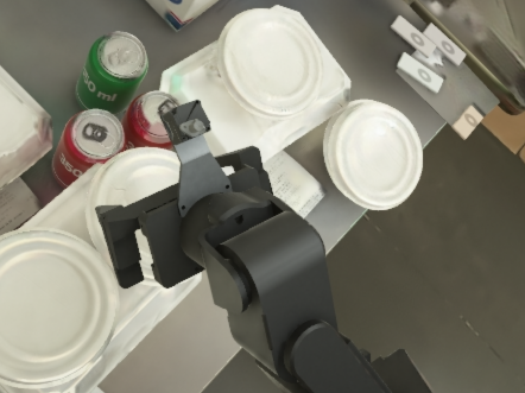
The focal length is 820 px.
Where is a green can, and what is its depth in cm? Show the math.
Position in the image: (122, 51)
Opposite edges: (84, 63), (140, 84)
Size in pixels = √((140 - 84)² + (84 - 63)²) = 60 px
Real size ≈ 6.6 cm
Depth = focal length · real size / size in pixels = 820 · 6.6 / 60 = 90.2 cm
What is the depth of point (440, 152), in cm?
216.7
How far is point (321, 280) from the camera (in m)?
0.576
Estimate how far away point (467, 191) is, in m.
2.158
